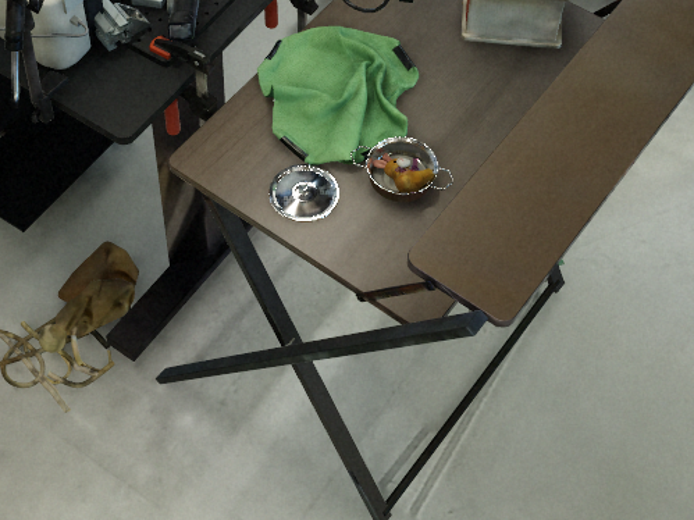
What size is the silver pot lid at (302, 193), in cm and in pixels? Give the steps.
Real size ~ 9.7 cm
Opposite edges: (268, 193), (339, 193)
Size in the image = 339 - 268 = 71 px
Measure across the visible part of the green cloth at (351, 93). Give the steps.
Real size ~ 19.0 cm
Opposite edges: (274, 97), (403, 92)
Size in the image = sqrt((403 - 274)**2 + (97 - 92)**2) = 129 px
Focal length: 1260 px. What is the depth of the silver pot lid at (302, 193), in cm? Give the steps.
Depth = focal length * real size / size in the image = 1260 * 9.7 / 71 = 172.1 cm
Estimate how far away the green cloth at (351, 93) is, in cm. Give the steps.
Depth = focal length * real size / size in the image = 1260 * 19.0 / 129 = 185.6 cm
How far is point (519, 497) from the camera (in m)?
2.202
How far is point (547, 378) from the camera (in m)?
2.346
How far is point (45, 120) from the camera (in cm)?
185.3
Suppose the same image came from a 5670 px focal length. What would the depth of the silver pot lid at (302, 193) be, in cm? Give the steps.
Depth = focal length * real size / size in the image = 5670 * 9.7 / 71 = 774.6 cm
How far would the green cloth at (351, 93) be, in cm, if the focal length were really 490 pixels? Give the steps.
Depth = focal length * real size / size in the image = 490 * 19.0 / 129 = 72.2 cm
